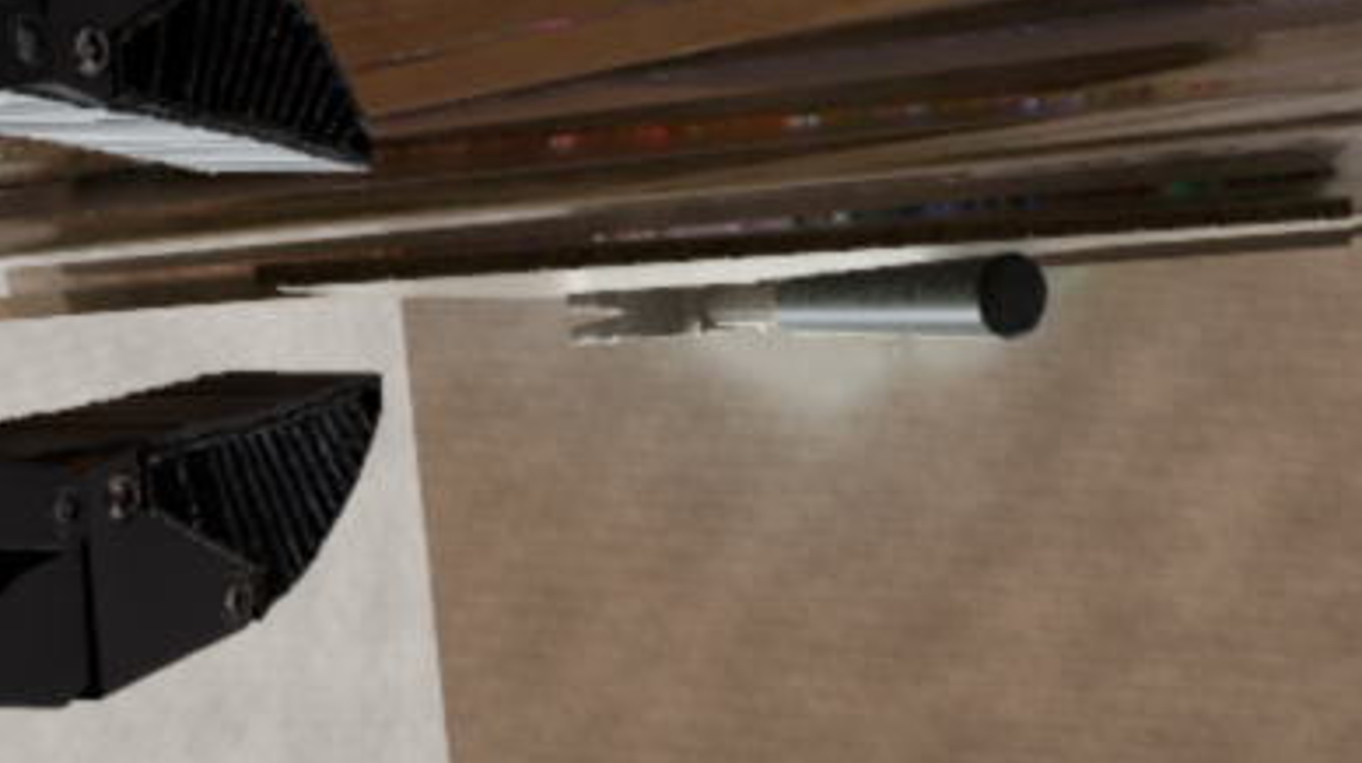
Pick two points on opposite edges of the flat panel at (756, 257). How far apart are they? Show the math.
Physical size ≈ 22.9 cm
Opposite edges: (259, 288), (1319, 223)
Size in pixels = √((1319 - 259)² + (288 - 223)²) = 1062 px
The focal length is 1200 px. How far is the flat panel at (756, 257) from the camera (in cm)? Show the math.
Depth = focal length × physical size / size in pixels = 1200 × 22.9 / 1062 = 25.9 cm
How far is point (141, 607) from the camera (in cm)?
12.7
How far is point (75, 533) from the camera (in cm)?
11.6
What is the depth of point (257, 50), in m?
0.150
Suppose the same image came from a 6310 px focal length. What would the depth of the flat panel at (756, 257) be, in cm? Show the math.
Depth = focal length × physical size / size in pixels = 6310 × 22.9 / 1062 = 136.1 cm
